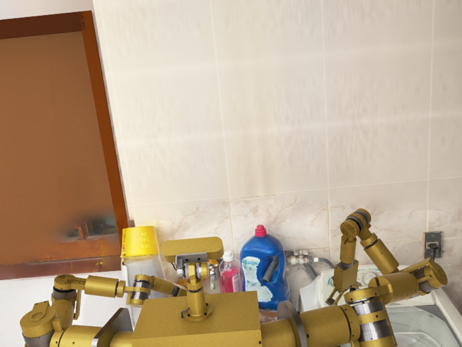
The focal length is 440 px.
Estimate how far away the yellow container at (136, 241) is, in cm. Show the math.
Actual size: about 14.0 cm
Opposite edges: (122, 243), (156, 239)
Apparent size = sqrt((156 - 122)^2 + (243 - 239)^2) = 34 px
Depth = focal length * actual size / apparent size = 440 * 14.0 / 34 = 181.2 cm
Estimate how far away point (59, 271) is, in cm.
195.6
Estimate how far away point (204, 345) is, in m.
1.035
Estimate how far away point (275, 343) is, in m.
1.087
